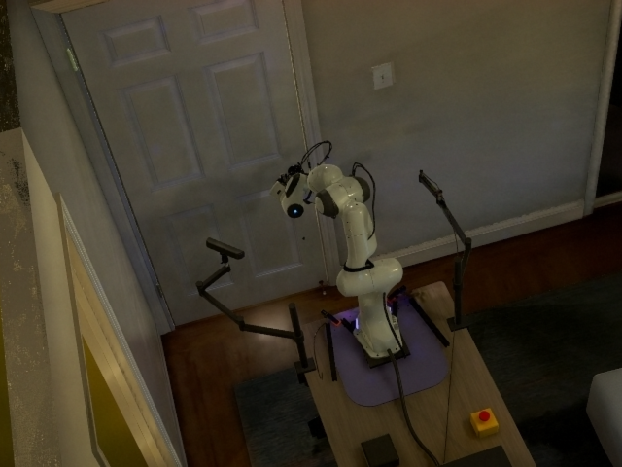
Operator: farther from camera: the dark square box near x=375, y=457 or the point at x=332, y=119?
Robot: That would be the point at x=332, y=119.
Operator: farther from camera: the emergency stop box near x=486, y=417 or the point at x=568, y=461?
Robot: That would be the point at x=568, y=461.
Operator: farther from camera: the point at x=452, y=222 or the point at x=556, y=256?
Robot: That would be the point at x=556, y=256.
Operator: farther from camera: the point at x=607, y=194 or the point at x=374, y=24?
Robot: That would be the point at x=607, y=194.
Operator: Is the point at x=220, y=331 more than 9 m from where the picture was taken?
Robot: no
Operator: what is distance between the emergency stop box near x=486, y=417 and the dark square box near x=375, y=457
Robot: Estimated: 0.44 m.
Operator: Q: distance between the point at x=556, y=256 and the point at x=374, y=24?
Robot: Roughly 1.80 m in a straight line.
